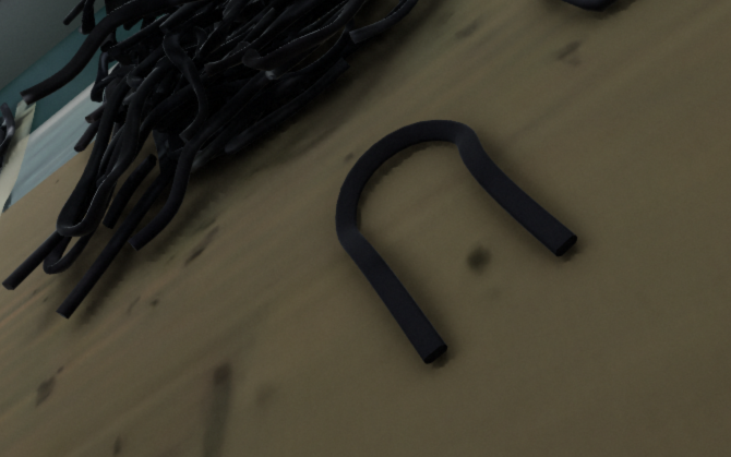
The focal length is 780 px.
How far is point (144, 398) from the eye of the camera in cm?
14.4

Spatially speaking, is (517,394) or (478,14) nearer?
(517,394)

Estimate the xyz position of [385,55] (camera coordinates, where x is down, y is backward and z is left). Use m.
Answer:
(-0.039, -0.174, -0.005)

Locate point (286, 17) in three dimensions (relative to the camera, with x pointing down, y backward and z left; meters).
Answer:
(-0.045, -0.163, 0.017)

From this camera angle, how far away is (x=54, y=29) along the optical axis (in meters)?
0.431

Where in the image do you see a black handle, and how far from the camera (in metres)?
(477, 164), 0.120 metres

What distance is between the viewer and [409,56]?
167mm

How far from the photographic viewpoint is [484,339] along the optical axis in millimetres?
105

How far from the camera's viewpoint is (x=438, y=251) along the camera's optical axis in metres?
0.122

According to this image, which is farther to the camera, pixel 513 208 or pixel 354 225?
pixel 354 225

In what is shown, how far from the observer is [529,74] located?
13.7 cm

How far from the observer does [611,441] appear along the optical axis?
0.283ft

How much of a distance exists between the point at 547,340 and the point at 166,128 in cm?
12.8

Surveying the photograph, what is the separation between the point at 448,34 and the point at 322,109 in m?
0.033

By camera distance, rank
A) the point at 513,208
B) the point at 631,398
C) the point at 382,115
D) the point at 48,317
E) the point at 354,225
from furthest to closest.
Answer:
the point at 48,317 > the point at 382,115 > the point at 354,225 > the point at 513,208 > the point at 631,398

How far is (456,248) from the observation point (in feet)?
0.394

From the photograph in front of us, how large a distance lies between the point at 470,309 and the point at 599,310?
1.9cm
